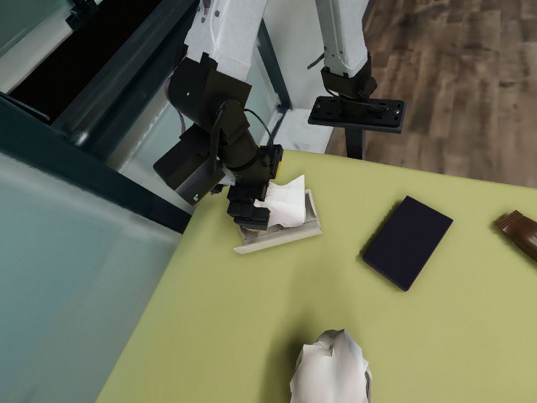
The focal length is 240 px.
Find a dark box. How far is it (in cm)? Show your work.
Location: (427, 224)
Endpoints: (383, 276), (429, 207)
Apparent size = √((429 − 383)² + (276 − 207)²) = 83 px
Real size ≈ 14.1 cm
Depth = focal length × real size / apparent size = 240 × 14.1 / 83 = 40.8 cm
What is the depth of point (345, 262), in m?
0.44
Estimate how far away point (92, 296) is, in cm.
75.0
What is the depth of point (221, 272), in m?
0.50
